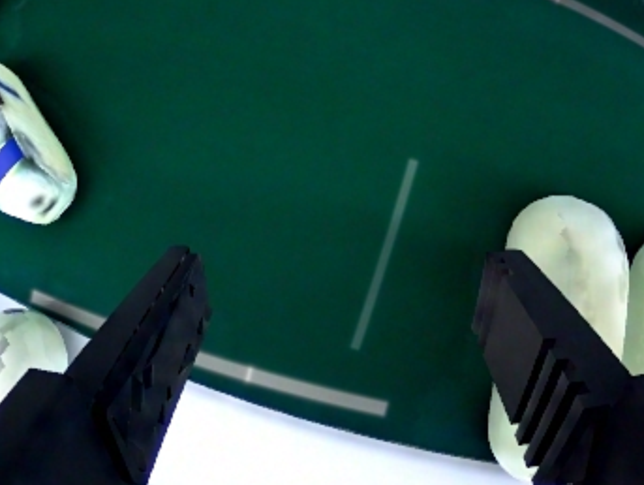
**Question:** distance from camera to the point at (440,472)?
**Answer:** 5.1 inches

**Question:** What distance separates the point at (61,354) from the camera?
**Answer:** 5.1 inches

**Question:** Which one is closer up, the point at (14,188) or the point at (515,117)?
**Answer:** The point at (14,188)

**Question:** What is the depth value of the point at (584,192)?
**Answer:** 5.4 inches

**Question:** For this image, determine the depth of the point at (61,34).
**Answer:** 6.0 inches

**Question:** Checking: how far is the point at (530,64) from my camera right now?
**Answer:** 5.6 inches

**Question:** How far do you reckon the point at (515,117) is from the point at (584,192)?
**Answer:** 1.6 inches

